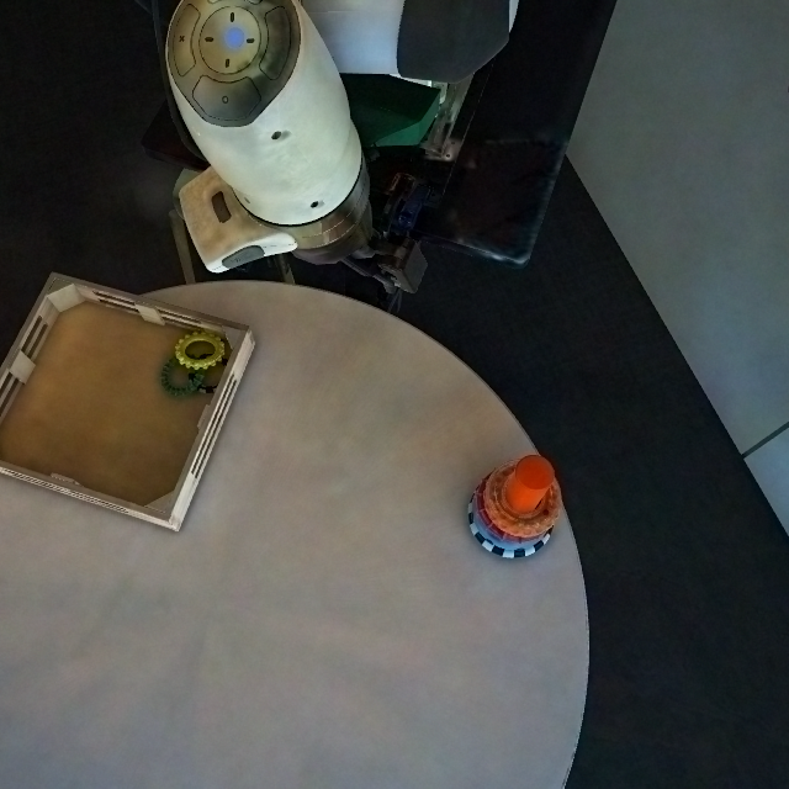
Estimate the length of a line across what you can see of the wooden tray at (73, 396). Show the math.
Actual span ≈ 31.1 cm
Edges: (4, 359), (219, 430)
Apparent span = √((219 − 4)² + (430 − 359)²) = 226 px
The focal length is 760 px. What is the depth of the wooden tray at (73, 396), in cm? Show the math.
Depth = focal length × actual span ÷ apparent span = 760 × 31.1 ÷ 226 = 104.6 cm
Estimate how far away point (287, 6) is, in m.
0.360
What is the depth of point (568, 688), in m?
0.886
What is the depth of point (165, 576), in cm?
95.7
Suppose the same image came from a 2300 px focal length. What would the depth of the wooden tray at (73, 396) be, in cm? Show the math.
Depth = focal length × actual span ÷ apparent span = 2300 × 31.1 ÷ 226 = 316.5 cm
